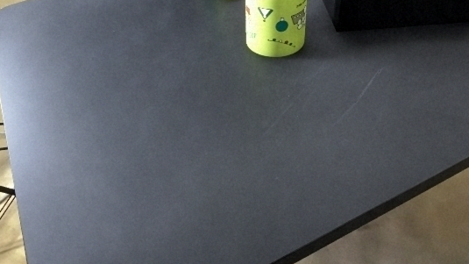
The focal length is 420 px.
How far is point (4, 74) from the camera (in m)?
0.651
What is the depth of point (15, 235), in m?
1.276
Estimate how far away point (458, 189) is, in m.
1.216
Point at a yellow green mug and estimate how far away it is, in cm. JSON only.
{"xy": [281, 12], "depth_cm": 55.4}
